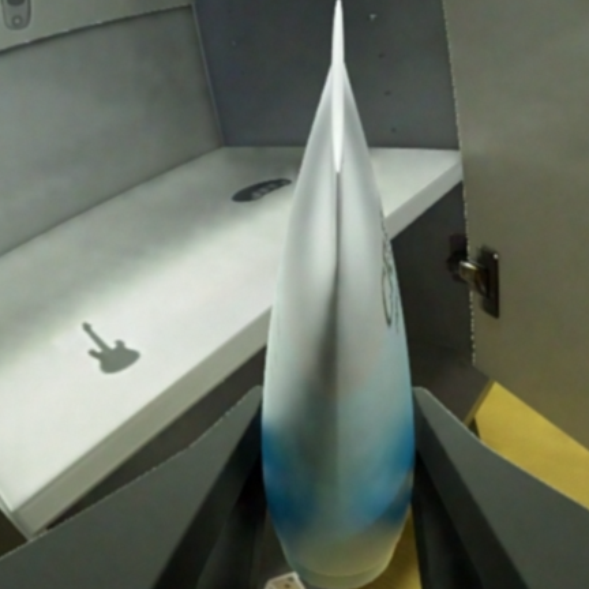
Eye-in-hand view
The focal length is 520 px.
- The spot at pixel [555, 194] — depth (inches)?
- The spot at pixel [555, 194] sits about 11.0 in away.
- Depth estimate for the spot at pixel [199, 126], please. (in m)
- Approximately 0.522 m.
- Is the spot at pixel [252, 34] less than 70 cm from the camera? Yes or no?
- Yes
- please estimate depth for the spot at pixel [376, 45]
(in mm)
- 371 mm.
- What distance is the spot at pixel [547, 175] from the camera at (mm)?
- Approximately 280 mm.
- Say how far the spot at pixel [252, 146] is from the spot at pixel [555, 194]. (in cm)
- Best guess: 33.0 cm.
